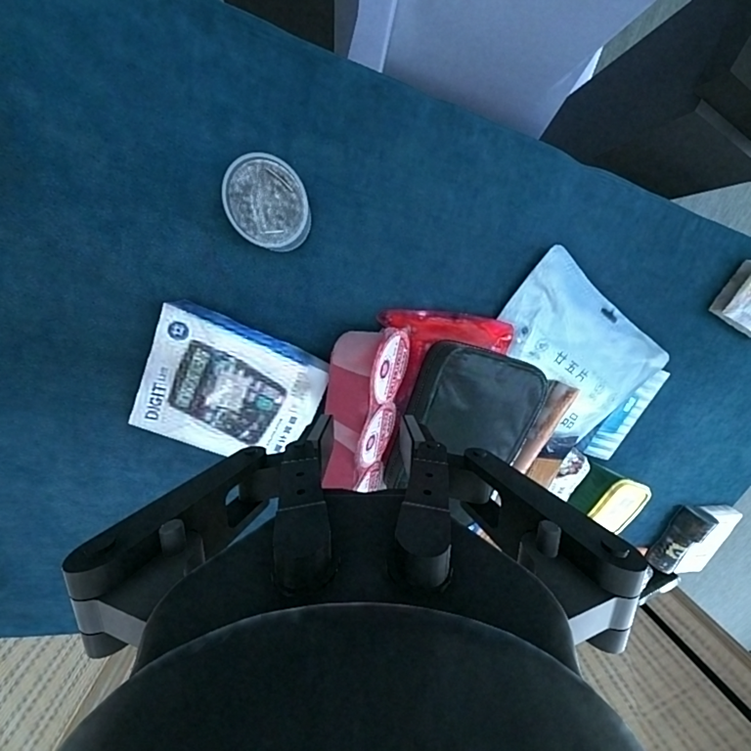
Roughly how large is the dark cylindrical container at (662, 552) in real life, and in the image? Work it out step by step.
Physical span ≈ 8.3 cm
Opposite edges: (655, 568), (681, 534)
Apparent span = √((681 - 655)² + (568 - 534)²) = 43 px
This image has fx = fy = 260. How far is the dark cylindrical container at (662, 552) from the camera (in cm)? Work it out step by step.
Depth = focal length · physical span / apparent span = 260 · 8.3 / 43 = 50.2 cm
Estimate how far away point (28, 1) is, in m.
0.168
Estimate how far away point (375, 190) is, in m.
0.234
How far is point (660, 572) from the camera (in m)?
0.505
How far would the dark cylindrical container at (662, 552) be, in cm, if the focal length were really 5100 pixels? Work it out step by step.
Depth = focal length · physical span / apparent span = 5100 · 8.3 / 43 = 984.4 cm
